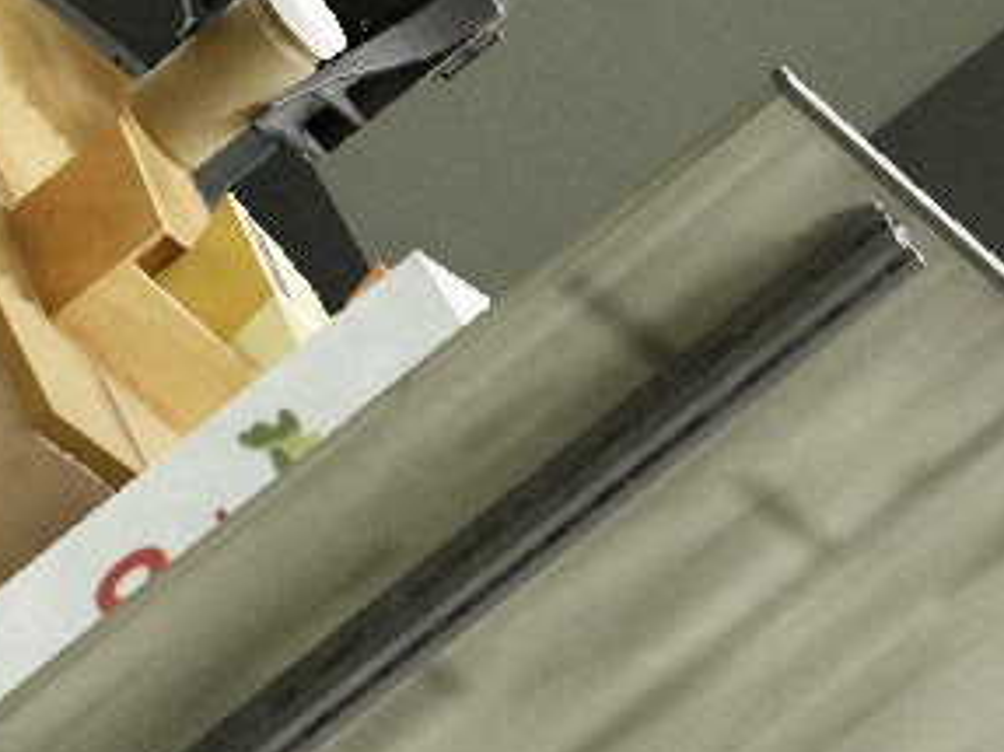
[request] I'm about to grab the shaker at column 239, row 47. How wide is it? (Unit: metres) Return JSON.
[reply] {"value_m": 0.04}
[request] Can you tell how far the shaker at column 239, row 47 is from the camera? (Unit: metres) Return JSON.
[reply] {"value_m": 2.91}
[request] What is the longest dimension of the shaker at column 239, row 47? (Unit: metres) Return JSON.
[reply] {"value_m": 0.07}
